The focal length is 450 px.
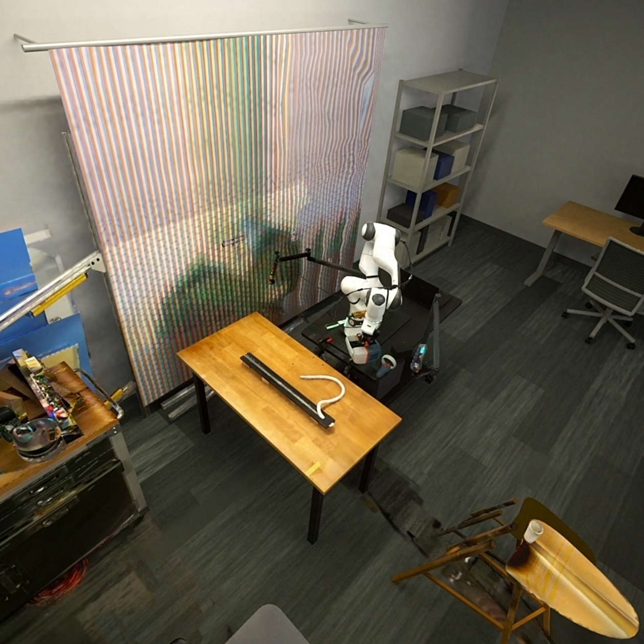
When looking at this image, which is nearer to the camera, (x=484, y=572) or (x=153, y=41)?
(x=153, y=41)

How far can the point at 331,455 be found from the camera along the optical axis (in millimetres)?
2175

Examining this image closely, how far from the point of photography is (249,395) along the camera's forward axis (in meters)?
2.423

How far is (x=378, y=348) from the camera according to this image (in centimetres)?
247.2

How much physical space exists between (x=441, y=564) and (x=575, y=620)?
588mm

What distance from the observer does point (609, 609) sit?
1736mm

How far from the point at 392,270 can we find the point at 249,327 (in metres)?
1.026

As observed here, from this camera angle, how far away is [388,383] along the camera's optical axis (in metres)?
2.751

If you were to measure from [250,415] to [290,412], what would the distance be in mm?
208

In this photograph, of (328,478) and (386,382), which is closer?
(328,478)

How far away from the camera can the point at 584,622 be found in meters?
1.698

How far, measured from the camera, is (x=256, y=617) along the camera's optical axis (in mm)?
1813

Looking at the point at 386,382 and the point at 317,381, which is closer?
the point at 317,381

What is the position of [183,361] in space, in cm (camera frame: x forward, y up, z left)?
(259.2, -23.1, 79.6)

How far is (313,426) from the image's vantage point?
230.0 cm

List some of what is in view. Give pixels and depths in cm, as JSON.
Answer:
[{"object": "headset", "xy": [365, 352], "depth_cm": 242.6}, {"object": "black grooved bar", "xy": [296, 396], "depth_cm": 237.9}, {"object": "stool", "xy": [547, 582], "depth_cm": 180.0}]

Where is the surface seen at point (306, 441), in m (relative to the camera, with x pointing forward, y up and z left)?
(2.225, -0.592, 0.076)

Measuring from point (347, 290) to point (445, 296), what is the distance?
3.264ft
